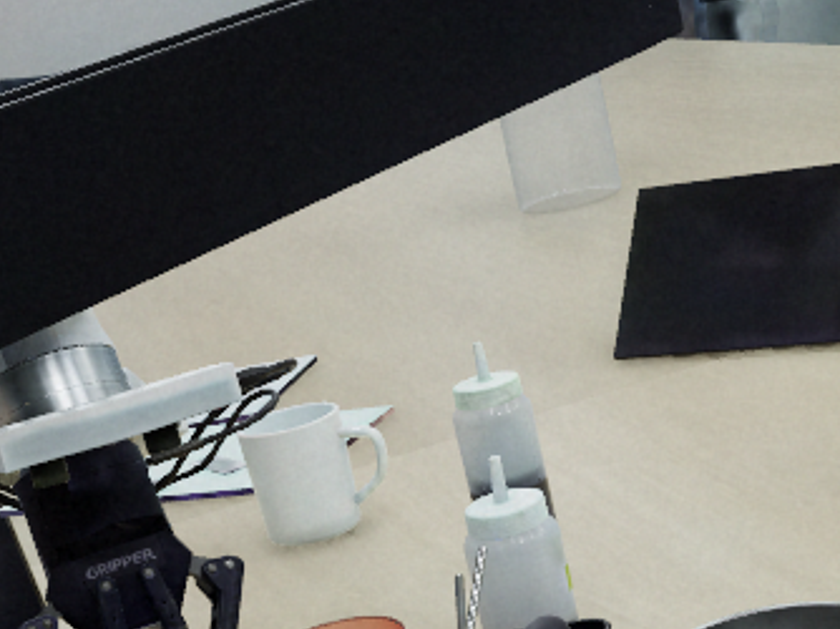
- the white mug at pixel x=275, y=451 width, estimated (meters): 0.10
